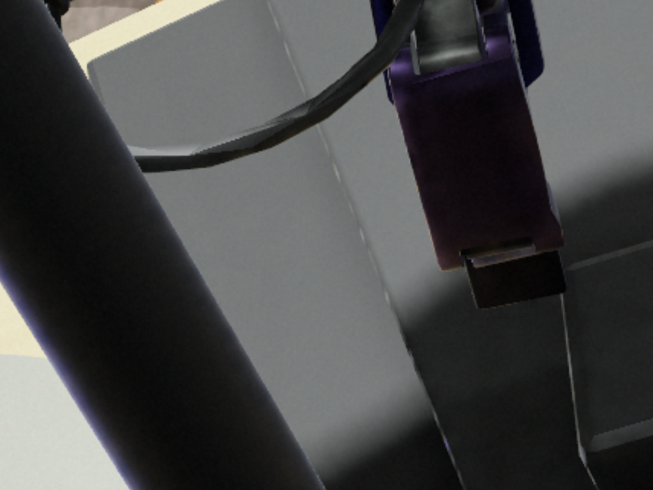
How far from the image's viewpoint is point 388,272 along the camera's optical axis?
1.147 m

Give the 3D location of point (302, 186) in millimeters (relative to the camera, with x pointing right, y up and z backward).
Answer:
(-7, 16, -1222)

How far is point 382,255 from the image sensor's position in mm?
1152

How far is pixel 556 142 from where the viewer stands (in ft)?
3.793

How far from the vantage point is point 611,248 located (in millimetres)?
1123

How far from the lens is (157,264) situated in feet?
2.059

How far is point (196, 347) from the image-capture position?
2.093 feet

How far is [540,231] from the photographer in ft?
3.105

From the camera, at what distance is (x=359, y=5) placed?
4.009 ft

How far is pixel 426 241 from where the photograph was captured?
1149 millimetres

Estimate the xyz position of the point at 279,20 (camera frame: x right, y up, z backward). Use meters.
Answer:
(-0.013, 0.062, -1.231)

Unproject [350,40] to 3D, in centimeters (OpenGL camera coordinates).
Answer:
(0.7, 5.6, -121.4)
